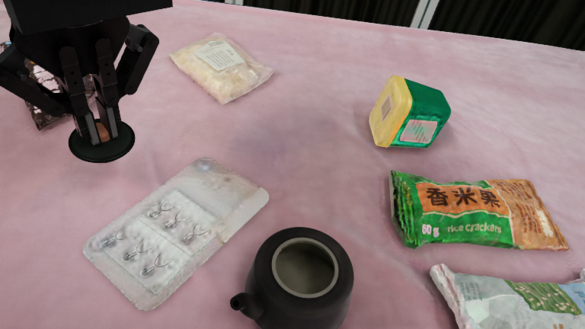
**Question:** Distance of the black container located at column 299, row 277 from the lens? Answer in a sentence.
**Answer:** It's 15.2 in away.

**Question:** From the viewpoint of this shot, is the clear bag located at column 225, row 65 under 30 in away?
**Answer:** yes

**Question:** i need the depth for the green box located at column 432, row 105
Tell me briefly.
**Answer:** Around 19.9 in.

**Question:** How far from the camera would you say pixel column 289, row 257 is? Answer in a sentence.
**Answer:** I'd say 15.7 in.

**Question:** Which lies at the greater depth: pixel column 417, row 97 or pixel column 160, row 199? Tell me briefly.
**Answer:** Pixel column 417, row 97, by depth.

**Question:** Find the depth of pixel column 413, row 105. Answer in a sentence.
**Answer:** The camera is 19.5 in from pixel column 413, row 105.

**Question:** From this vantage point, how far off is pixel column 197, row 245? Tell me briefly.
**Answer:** Looks like 15.4 in.

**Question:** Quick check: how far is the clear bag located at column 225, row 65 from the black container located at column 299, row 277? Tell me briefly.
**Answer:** approx 13.5 in

